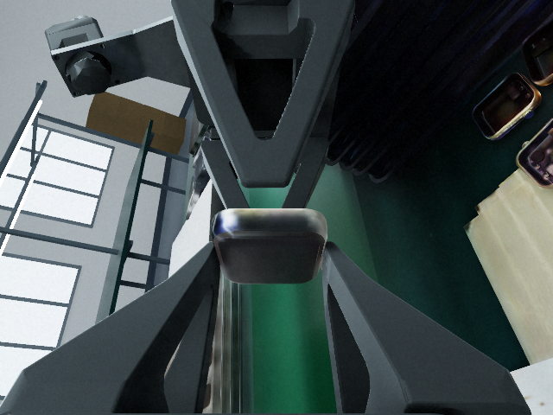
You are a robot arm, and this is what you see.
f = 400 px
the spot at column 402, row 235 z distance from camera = 38 cm
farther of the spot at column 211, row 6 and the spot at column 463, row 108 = The spot at column 463, row 108
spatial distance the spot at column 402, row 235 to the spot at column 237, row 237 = 29 cm
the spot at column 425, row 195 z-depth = 36 cm
